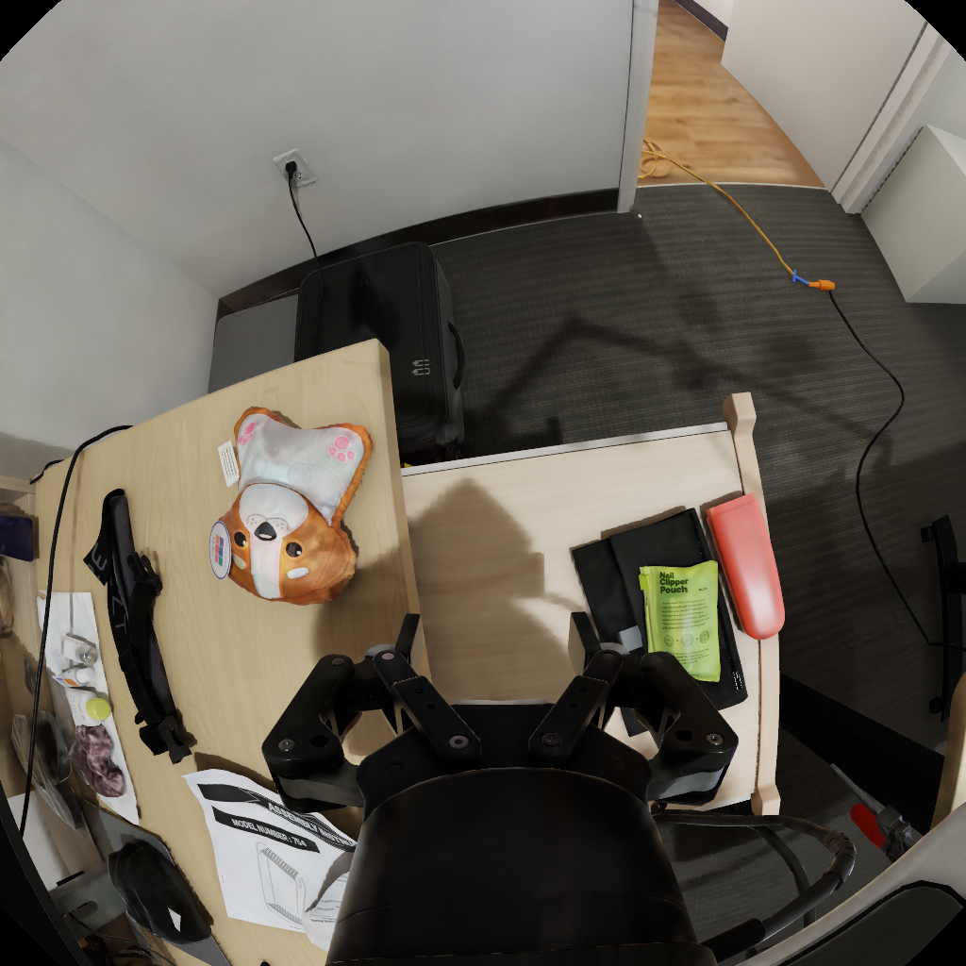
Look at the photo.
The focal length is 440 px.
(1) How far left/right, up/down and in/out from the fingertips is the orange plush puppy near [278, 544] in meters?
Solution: left: 0.13; up: 0.03; forward: 0.04
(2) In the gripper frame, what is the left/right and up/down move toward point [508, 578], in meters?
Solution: right: 0.01; down: 0.03
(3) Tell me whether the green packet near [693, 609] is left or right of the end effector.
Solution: right
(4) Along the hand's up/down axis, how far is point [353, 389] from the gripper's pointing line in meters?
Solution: up: 0.12
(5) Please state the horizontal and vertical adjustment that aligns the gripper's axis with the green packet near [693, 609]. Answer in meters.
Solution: right: 0.15; down: 0.04
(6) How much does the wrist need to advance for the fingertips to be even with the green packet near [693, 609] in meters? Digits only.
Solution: 0.07
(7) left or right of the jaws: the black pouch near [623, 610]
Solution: right
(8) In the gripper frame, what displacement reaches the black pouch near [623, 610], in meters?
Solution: right: 0.10; down: 0.05; forward: 0.10
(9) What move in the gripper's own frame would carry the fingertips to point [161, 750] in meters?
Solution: left: 0.31; down: 0.19; forward: 0.04
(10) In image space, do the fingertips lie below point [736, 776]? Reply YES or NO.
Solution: NO
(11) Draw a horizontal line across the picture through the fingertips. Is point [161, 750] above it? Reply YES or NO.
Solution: NO
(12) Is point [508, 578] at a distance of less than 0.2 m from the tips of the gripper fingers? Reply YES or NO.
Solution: YES
